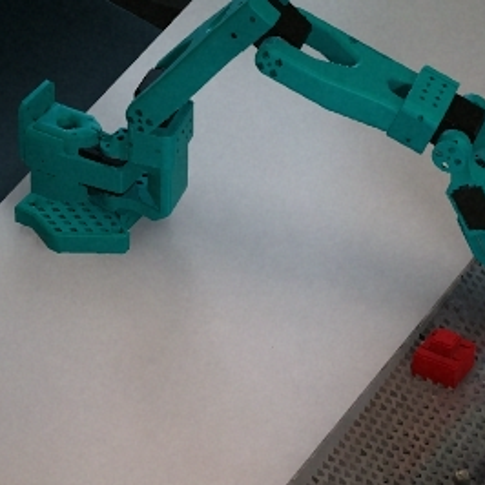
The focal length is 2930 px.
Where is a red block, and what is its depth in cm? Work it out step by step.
Position in the image: (449, 360)
Endpoints: (418, 348), (470, 368)
Apparent span = sqrt((470 - 418)**2 + (368 - 348)**2) = 56 px
Physical span ~ 4.0 cm
Depth = focal length * physical span / apparent span = 2930 * 4.0 / 56 = 209.3 cm
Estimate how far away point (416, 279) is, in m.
2.092
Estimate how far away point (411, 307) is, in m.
2.068
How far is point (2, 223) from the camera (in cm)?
212.4
